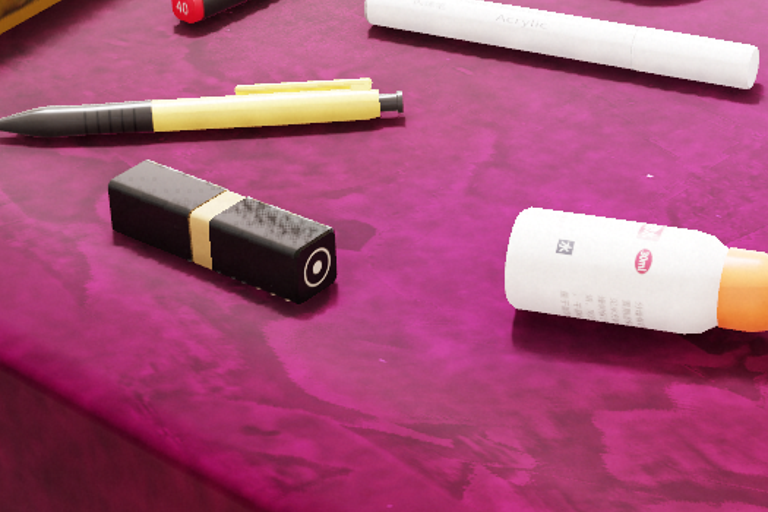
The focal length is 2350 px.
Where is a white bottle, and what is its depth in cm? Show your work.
Location: (616, 271)
Opposite edges: (506, 256), (719, 286)
Size in pixels = sqrt((719 - 506)^2 + (286 - 256)^2) = 215 px
Physical size ≈ 6.3 cm
Depth = focal length * physical size / size in pixels = 2350 * 6.3 / 215 = 68.9 cm
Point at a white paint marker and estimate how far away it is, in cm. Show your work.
Location: (594, 43)
Opposite edges: (364, 2), (631, 47)
Size in pixels = sqrt((631 - 364)^2 + (47 - 2)^2) = 271 px
Physical size ≈ 10.3 cm
Depth = focal length * physical size / size in pixels = 2350 * 10.3 / 271 = 89.3 cm
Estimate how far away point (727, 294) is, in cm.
67.4
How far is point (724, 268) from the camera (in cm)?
67.5
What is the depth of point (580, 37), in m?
0.835
